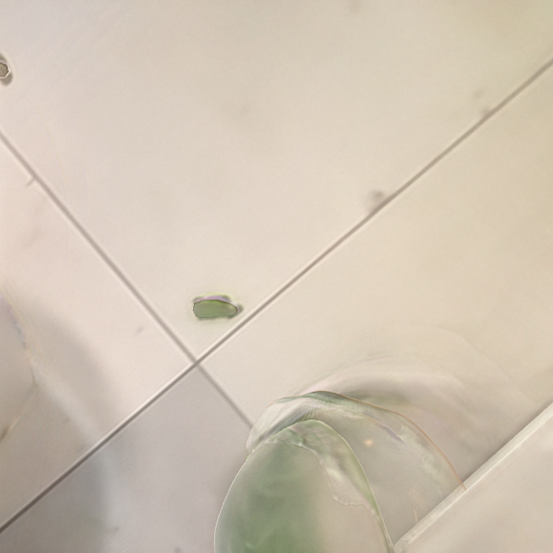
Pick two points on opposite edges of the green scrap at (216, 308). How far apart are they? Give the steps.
Physical size ≈ 4.5 cm
Edge pixels: (193, 308), (237, 308)
Size in the image = 237 - 193 = 44 px
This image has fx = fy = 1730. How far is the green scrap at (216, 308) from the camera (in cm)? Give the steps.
Distance from the camera = focal length * physical size / size in the image = 1730 * 4.5 / 44 = 176.9 cm
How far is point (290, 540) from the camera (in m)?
1.644
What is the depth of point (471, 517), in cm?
165.2
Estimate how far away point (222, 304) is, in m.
1.777
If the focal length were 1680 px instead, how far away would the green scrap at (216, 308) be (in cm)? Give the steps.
Distance from the camera = focal length * physical size / size in the image = 1680 * 4.5 / 44 = 171.8 cm
